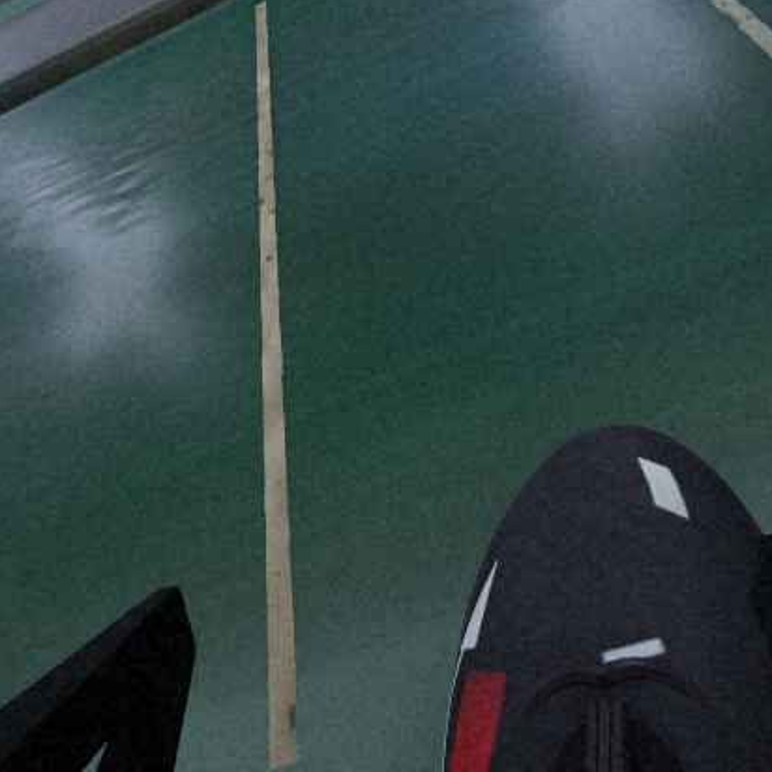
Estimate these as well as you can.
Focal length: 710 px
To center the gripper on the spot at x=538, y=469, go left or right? right
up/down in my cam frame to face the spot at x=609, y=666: down
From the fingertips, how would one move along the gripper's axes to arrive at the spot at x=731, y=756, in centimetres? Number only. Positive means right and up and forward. [5.1, -4.8, 0.6]
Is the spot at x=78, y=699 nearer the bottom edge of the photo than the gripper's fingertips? yes
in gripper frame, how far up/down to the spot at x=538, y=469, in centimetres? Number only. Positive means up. -3.4
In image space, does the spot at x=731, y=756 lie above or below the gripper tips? below
